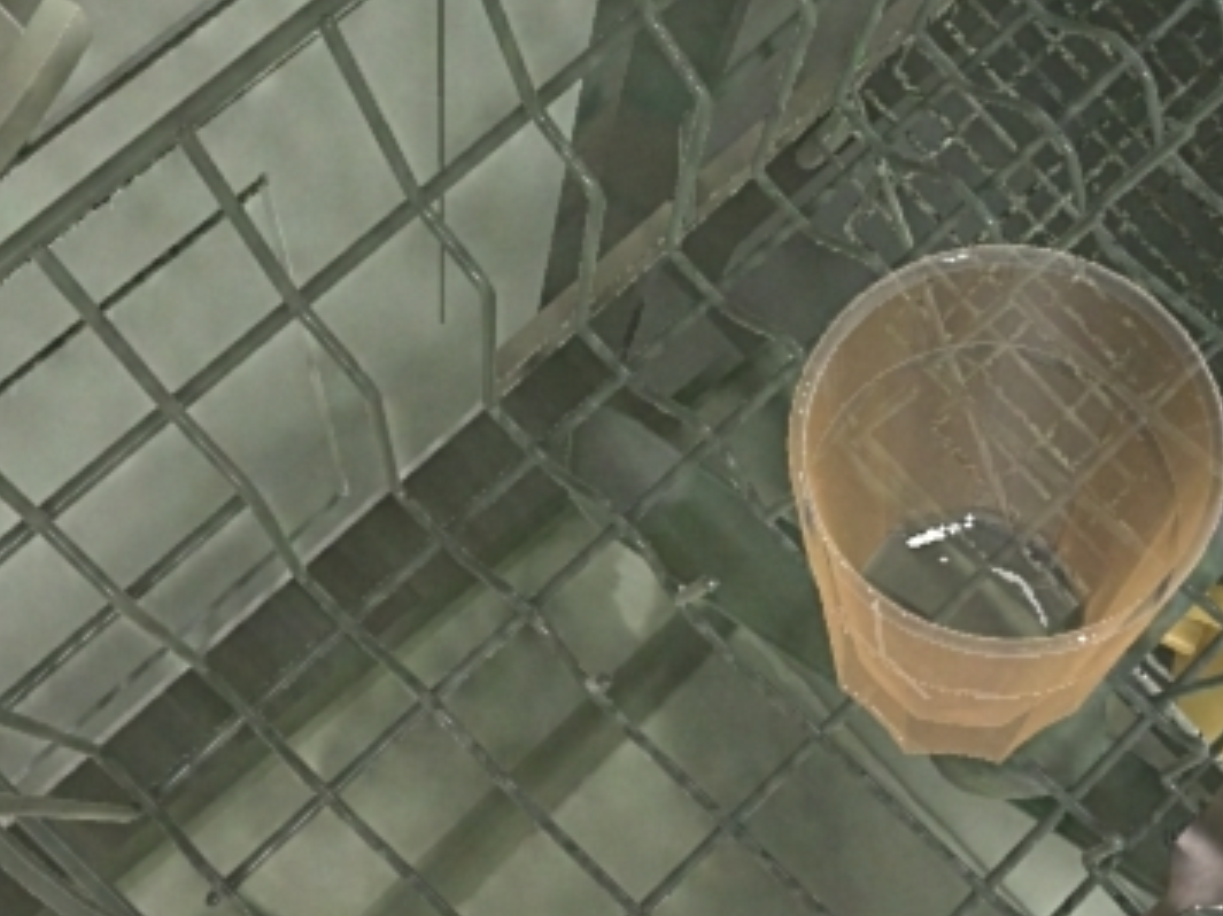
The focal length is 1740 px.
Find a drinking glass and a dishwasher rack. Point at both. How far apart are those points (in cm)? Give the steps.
Drinking glass: pixel (1018, 504), depth: about 44.0 cm
Dishwasher rack: pixel (673, 525), depth: about 48.1 cm
Offset across the image: about 9.1 cm
Depth offset = 48.1 - 44.0 = 4.1 cm
Distance = sqrt(offset across the image^2 + depth offset^2) = sqrt(9.1^2 + 4.1^2) = 10.0 cm
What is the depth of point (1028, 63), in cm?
82.8
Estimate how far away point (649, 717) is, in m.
0.752
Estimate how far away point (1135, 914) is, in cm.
48.0
